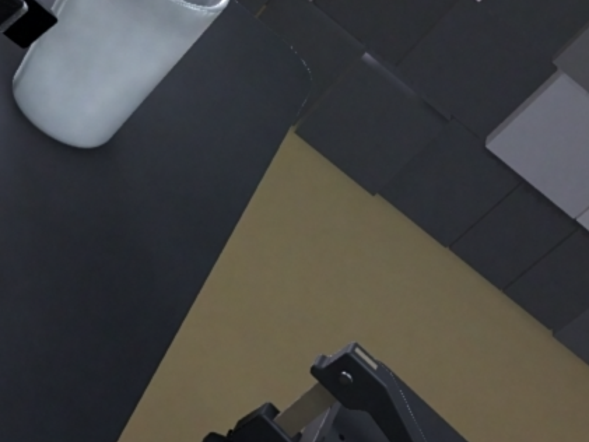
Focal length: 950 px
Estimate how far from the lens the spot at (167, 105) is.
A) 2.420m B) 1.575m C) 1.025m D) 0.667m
D
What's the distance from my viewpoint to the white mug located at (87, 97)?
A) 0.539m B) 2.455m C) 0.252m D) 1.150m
A
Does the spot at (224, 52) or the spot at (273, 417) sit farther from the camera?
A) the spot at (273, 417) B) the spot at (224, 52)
B
